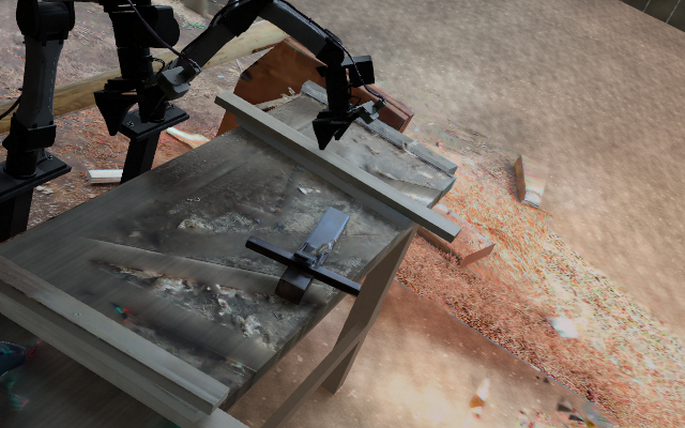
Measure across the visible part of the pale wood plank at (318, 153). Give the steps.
Real size ≈ 76.3 cm
Endpoints: (218, 94), (456, 235)
Apparent size = √((456 - 218)² + (235 - 94)²) = 277 px
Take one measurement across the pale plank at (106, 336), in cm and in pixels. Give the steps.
Real size ≈ 5.8 cm
Endpoints: (99, 350), (115, 322)
Apparent size = √((115 - 99)² + (350 - 322)²) = 32 px
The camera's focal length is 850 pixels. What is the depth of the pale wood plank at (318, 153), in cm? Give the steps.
Distance = focal length · real size / apparent size = 850 · 76.3 / 277 = 234.1 cm
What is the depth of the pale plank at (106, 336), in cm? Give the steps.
Distance = focal length · real size / apparent size = 850 · 5.8 / 32 = 154.1 cm
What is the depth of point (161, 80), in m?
1.483
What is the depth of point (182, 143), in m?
3.681
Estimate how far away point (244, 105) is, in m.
2.355
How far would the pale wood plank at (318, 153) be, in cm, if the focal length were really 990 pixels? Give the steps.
Distance = focal length · real size / apparent size = 990 · 76.3 / 277 = 272.7 cm
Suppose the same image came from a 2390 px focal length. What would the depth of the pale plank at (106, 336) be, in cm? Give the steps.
Distance = focal length · real size / apparent size = 2390 · 5.8 / 32 = 433.2 cm
